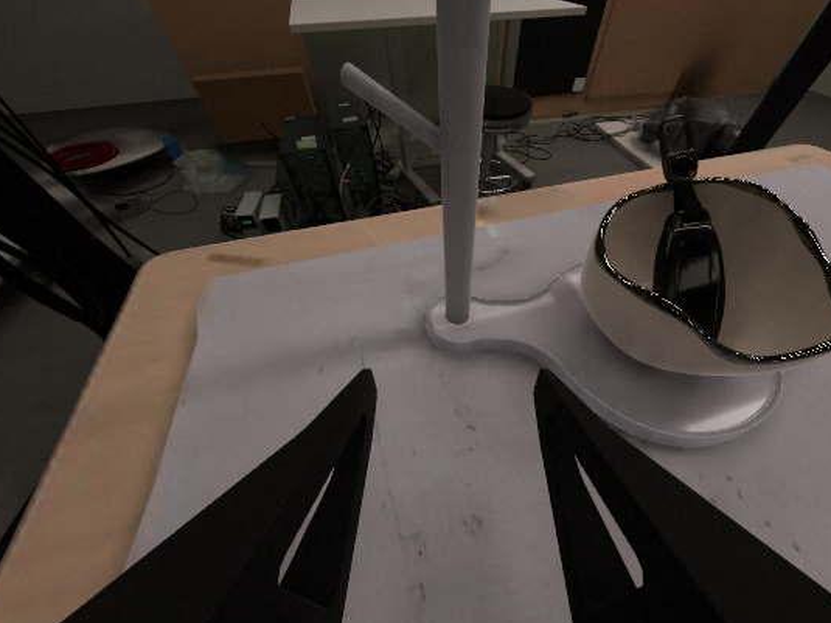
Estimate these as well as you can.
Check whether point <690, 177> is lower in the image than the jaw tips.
No
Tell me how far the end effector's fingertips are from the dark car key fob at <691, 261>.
18.4 centimeters
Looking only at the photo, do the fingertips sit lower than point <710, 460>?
No
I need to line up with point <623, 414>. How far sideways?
Right 10.9 centimeters
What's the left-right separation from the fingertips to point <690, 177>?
Right 15.3 centimeters
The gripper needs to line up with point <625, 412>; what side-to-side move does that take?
Right 11.1 centimeters
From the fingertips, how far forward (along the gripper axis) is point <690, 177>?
14.1 centimeters
